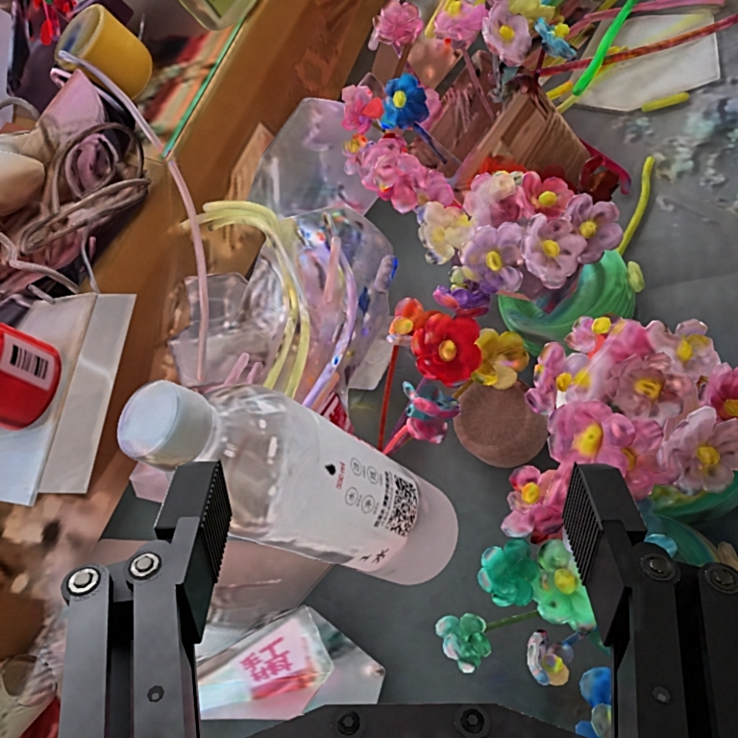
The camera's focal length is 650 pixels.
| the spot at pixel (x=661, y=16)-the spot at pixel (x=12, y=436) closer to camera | spot at pixel (x=12, y=436) |
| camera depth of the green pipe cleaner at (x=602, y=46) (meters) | 0.434 |
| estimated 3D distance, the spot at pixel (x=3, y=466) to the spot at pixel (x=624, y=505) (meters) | 0.374 |
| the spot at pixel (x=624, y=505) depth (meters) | 0.122 |
